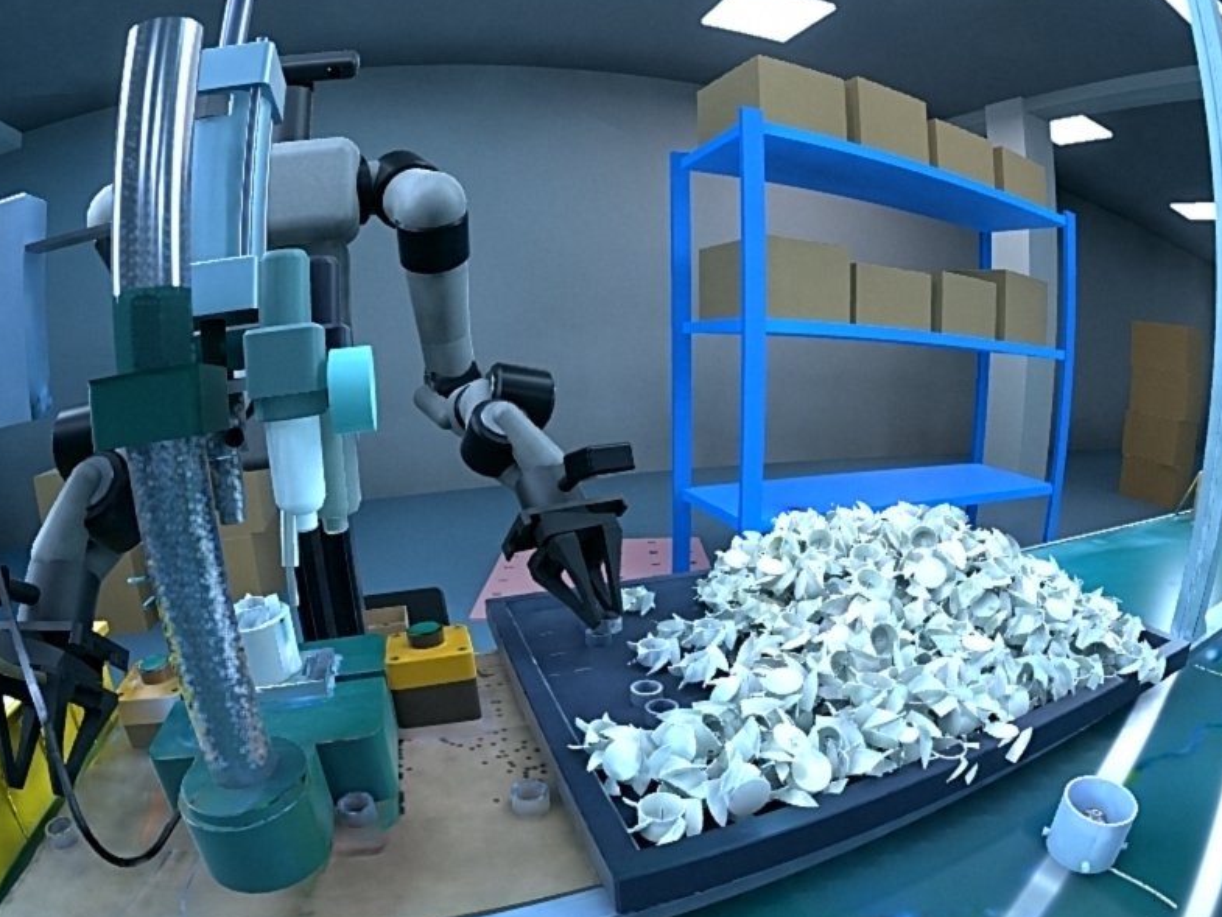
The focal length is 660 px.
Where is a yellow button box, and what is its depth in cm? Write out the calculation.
Location: (428, 696)
Endpoints: (425, 633), (438, 725)
Size in the image = sqrt((438 - 425)**2 + (725 - 633)**2) = 93 px
Actual size ~ 7.0 cm
Distance = focal length * actual size / size in the image = 660 * 7.0 / 93 = 49.7 cm
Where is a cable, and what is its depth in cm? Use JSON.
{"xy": [14, 628], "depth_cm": 22.5}
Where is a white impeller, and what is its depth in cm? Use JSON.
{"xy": [660, 825], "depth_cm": 32.2}
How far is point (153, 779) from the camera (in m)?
0.36
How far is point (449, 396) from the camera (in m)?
0.82
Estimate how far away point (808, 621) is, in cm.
49.5
